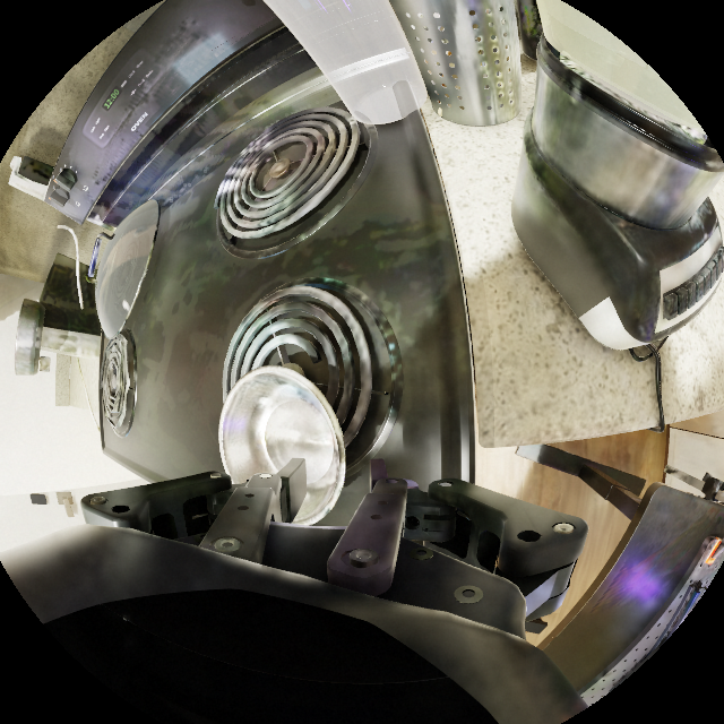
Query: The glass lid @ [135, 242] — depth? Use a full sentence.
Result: Looking through the camera, the glass lid @ [135, 242] is about 34.9 cm away.
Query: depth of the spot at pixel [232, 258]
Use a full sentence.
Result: Along the camera's viewing axis, the spot at pixel [232, 258] is 28.4 cm out.
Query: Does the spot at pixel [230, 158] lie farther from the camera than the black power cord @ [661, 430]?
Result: Yes.
